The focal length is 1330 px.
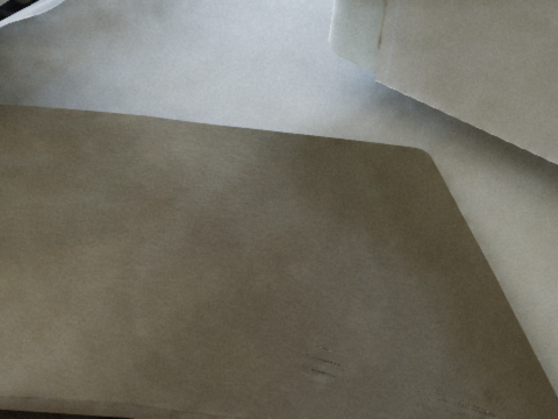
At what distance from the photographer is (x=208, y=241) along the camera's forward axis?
282 mm

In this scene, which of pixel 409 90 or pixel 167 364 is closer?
pixel 167 364

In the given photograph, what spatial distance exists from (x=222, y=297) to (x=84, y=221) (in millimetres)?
38

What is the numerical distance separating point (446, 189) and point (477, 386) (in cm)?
7.6

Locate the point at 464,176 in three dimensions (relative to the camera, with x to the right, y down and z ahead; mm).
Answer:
(46, -8, 330)

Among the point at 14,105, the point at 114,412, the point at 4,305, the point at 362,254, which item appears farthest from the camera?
the point at 14,105

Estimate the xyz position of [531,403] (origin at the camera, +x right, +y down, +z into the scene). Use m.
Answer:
(0.048, 0.037, 0.251)

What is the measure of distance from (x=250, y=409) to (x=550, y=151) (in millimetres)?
114

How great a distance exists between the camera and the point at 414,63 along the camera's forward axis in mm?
332

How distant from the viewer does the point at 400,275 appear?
0.282 metres

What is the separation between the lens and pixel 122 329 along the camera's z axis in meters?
0.252

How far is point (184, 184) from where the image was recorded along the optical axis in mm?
300

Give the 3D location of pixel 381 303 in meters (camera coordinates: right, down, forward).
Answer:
(0.021, 0.019, 0.272)

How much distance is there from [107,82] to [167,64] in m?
0.021

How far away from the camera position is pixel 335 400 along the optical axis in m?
0.243

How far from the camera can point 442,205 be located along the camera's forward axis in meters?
0.311

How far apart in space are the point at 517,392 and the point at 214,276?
65mm

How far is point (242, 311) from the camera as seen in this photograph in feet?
0.858

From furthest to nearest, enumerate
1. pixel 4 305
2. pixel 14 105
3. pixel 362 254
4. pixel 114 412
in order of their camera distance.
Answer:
pixel 14 105 → pixel 362 254 → pixel 4 305 → pixel 114 412

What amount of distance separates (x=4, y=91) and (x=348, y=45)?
0.090 metres

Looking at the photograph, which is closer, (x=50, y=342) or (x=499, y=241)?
(x=50, y=342)

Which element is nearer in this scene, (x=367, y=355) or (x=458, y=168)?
(x=367, y=355)

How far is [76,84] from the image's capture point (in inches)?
13.81
